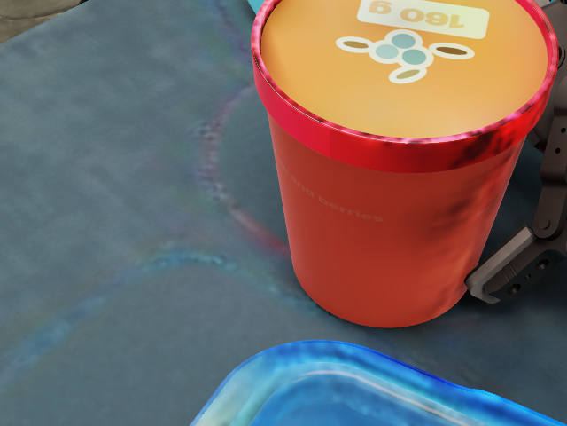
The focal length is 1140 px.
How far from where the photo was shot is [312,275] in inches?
19.21

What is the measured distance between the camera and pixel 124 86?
60.5cm

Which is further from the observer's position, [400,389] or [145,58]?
[145,58]

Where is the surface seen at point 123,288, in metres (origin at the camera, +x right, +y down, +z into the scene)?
(-0.072, 0.034, 0.511)

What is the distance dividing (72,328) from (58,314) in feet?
0.034

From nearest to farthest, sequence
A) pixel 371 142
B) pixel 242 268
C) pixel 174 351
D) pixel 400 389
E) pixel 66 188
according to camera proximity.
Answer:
pixel 400 389, pixel 371 142, pixel 174 351, pixel 242 268, pixel 66 188

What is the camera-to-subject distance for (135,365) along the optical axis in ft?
1.583

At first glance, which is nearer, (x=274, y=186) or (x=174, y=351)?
(x=174, y=351)

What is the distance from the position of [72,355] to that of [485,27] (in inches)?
8.59

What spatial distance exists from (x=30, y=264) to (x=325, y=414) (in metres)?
0.206

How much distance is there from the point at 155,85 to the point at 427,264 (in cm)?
21.3

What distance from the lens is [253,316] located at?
0.500 metres

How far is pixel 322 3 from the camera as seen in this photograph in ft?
1.480

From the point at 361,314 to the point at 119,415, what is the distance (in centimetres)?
11.0

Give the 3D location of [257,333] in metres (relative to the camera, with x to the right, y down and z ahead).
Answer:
(-0.011, 0.052, 0.494)

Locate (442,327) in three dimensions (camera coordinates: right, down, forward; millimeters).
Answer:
(69, 50, 497)

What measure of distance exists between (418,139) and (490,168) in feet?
0.138

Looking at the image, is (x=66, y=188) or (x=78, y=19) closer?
(x=66, y=188)

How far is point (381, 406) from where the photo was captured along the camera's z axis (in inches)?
13.96

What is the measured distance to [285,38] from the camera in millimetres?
436

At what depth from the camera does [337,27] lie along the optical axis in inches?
17.35

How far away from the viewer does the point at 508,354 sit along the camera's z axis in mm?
487

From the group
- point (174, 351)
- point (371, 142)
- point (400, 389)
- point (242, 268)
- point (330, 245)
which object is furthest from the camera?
point (242, 268)
